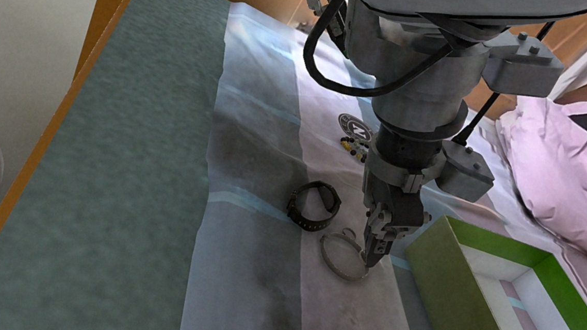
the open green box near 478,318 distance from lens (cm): 43.5
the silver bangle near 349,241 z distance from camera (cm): 50.8
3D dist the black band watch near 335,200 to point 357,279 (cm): 9.4
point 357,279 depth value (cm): 46.6
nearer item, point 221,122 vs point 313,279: point 313,279
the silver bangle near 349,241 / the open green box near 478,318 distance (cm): 15.0
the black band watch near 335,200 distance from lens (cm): 51.5
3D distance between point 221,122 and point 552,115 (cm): 74.3
